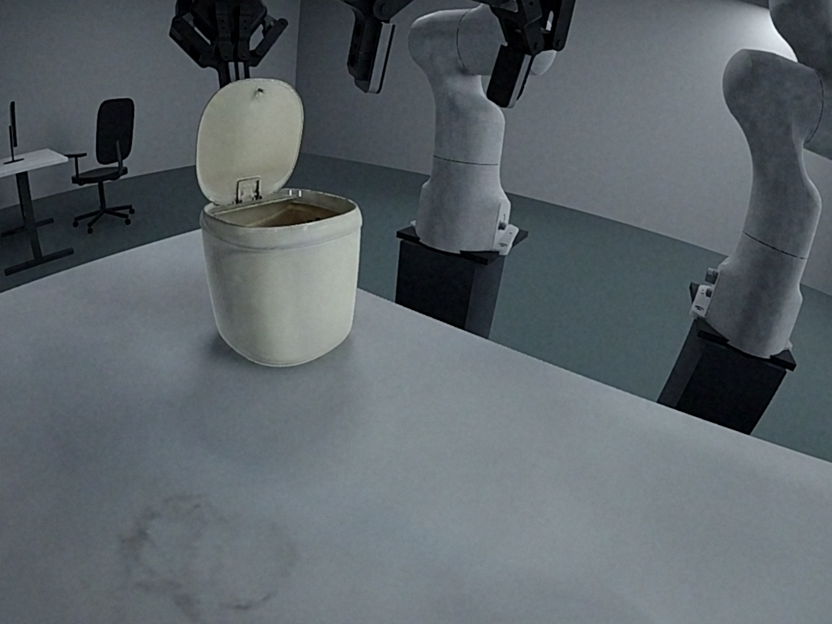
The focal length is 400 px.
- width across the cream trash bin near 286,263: 133mm
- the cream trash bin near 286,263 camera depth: 288mm
